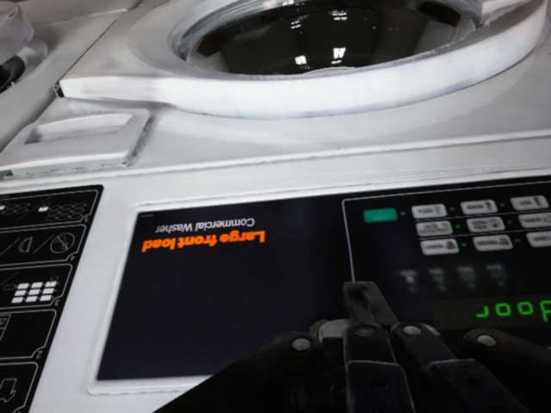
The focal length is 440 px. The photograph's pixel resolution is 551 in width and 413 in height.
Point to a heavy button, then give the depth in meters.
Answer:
(449, 247), 0.296 meters

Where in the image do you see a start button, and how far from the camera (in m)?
[389,212], 0.322 m

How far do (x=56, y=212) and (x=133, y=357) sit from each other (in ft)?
0.521

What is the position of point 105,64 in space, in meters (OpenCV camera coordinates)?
(-0.200, -0.167, 0.522)

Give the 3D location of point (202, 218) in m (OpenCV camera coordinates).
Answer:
(-0.056, 0.009, 0.344)

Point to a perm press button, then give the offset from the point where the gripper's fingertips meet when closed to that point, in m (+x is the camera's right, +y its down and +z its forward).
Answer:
(474, 226), offset (0.105, -0.025, 0.136)

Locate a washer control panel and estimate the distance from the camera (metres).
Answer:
[193, 267], 0.316 metres

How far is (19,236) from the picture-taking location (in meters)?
0.358

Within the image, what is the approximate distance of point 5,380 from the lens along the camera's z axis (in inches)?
11.04

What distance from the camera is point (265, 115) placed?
0.442 metres

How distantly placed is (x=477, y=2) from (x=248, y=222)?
1.533 feet

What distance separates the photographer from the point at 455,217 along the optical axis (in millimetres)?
311

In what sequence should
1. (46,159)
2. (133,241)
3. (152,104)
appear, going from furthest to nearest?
(152,104) > (46,159) > (133,241)

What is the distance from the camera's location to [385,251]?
30.2cm

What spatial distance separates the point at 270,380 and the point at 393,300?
19.2 cm

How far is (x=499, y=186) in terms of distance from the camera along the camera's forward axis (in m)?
0.323

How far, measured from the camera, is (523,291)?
270 mm

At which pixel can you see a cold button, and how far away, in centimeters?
[416,212], 31.8 centimeters

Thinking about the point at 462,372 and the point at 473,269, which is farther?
the point at 473,269

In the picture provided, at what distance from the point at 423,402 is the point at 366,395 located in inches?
0.91

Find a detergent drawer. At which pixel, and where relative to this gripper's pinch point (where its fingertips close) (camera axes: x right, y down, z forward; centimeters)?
[114, 144], offset (-18.0, -9.5, 24.2)

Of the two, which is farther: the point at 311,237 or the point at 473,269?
the point at 311,237

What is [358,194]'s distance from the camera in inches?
13.26
